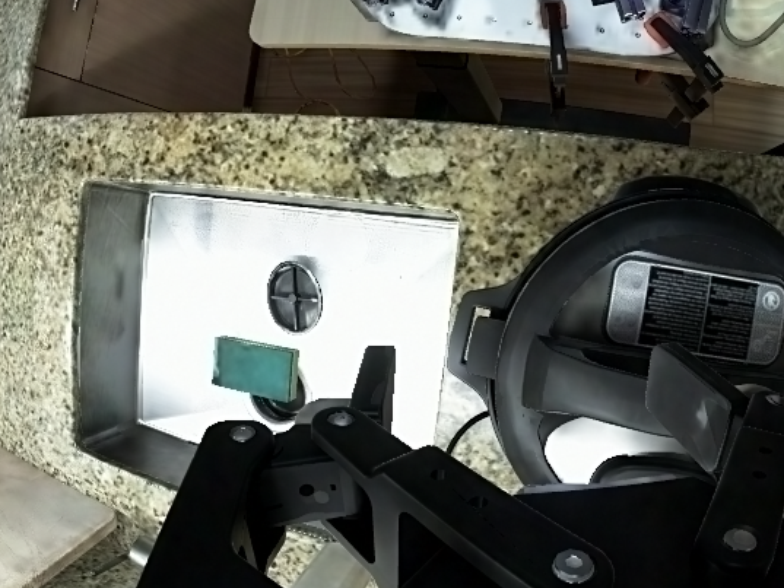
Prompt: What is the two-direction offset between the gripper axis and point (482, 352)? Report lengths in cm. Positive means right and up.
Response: 1, -7

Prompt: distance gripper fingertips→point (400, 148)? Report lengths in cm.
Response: 43

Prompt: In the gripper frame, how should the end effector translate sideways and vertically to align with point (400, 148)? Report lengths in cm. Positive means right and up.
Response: -4, 4

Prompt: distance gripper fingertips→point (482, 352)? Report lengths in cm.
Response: 19

